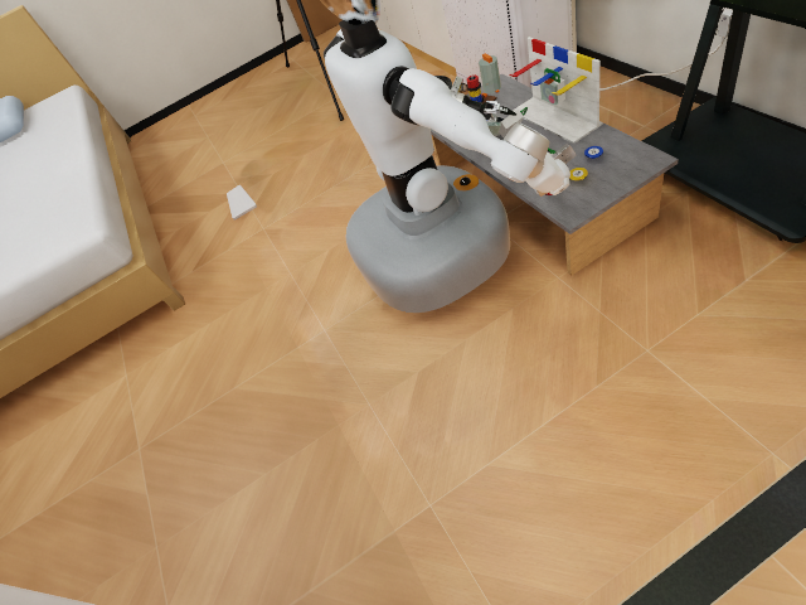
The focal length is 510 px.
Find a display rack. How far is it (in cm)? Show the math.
Location: (583, 95)
Opposite edges: (541, 128), (579, 53)
Size in the image = √((579 - 541)² + (128 - 53)²) = 84 px
True size ≈ 28.7 cm
Distance = focal length × true size / size in the image = 510 × 28.7 / 84 = 174.2 cm
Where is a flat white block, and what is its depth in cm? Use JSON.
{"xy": [238, 198], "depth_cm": 269.8}
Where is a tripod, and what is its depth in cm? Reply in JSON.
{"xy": [306, 20], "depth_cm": 281.8}
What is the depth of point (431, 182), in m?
1.611
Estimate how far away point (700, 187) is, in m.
1.773
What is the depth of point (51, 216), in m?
2.166
